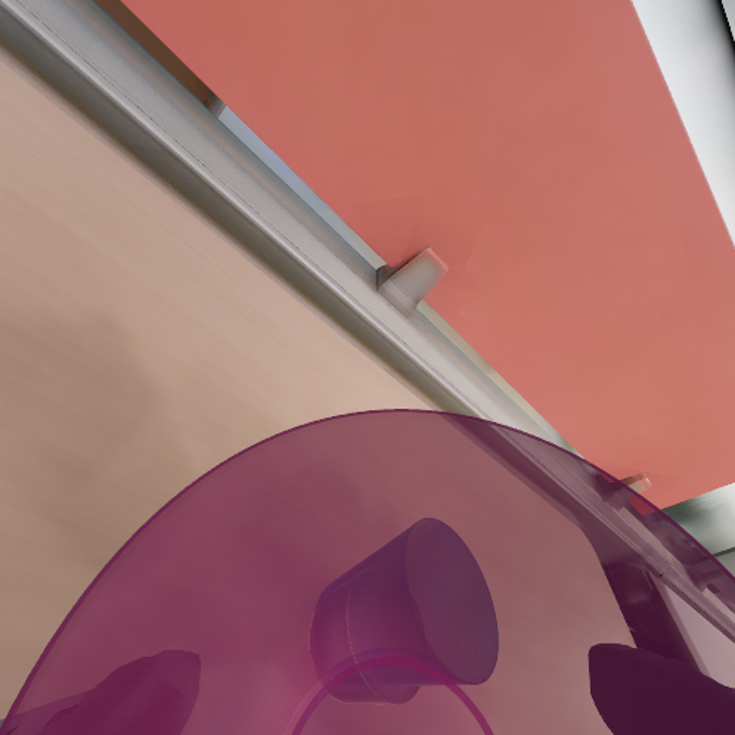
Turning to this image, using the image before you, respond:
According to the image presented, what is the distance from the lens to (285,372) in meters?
0.348

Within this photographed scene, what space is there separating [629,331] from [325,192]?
17.12 inches

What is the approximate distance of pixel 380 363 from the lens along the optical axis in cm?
53.0

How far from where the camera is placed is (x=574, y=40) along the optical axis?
0.348 m

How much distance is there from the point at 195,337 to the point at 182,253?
0.287ft

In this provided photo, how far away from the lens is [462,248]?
1.546 feet

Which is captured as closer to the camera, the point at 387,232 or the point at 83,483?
the point at 83,483

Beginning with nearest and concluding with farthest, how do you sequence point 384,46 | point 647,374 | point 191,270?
1. point 191,270
2. point 384,46
3. point 647,374

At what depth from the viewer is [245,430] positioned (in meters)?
0.280

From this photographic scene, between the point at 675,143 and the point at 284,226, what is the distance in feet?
1.312

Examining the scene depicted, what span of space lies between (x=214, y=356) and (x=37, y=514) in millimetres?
146

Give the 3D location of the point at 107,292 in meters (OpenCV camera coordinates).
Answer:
(-0.165, -0.048, 0.259)

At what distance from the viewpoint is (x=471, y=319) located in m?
0.534

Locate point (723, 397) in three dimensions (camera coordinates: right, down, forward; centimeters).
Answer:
(54.8, 4.6, 61.9)

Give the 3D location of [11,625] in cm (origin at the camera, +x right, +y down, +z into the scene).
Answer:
(-12.9, 9.3, 14.9)

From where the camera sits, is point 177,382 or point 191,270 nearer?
point 177,382

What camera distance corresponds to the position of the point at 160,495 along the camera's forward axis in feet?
0.701

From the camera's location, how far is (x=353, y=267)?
1.522 feet

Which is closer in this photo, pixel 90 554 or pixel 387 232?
pixel 90 554

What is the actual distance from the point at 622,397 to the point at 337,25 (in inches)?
23.83

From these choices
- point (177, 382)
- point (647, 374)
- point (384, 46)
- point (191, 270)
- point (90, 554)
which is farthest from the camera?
point (647, 374)

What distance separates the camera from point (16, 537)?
0.163m

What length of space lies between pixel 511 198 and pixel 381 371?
23.7 cm
